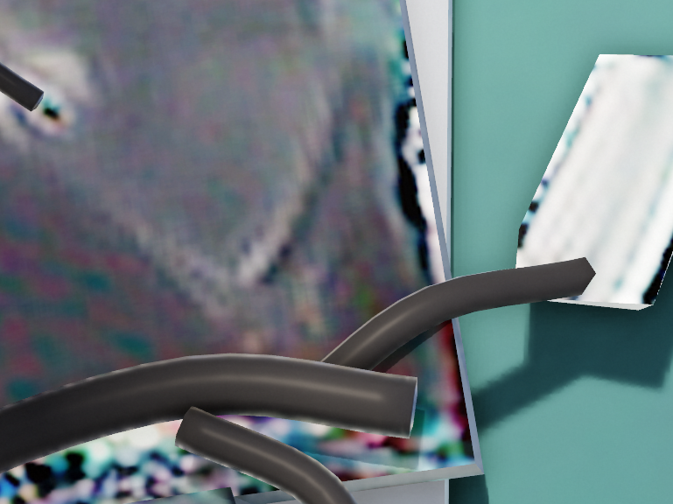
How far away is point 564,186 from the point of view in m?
0.44

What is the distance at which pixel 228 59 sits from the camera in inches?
17.07

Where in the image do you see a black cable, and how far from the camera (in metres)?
(637, 136), 0.437 metres

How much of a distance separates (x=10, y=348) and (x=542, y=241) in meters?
0.07

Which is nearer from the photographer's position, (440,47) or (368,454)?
(368,454)

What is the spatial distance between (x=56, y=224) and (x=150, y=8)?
0.03 meters

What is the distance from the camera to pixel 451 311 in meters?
0.42

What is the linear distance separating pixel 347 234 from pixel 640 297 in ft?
0.13

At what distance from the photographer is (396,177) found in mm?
429

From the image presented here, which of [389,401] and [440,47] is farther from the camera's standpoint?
[440,47]

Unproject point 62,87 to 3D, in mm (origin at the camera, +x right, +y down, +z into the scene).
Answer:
(-37, -22, 435)

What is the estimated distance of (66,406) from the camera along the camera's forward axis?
0.42m

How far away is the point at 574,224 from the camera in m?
0.44

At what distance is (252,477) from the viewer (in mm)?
425

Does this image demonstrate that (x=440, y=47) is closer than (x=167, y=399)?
No

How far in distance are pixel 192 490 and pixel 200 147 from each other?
0.05 m

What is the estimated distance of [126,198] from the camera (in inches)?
17.01

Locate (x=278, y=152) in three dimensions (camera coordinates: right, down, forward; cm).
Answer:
(-0.8, -1.3, 43.1)
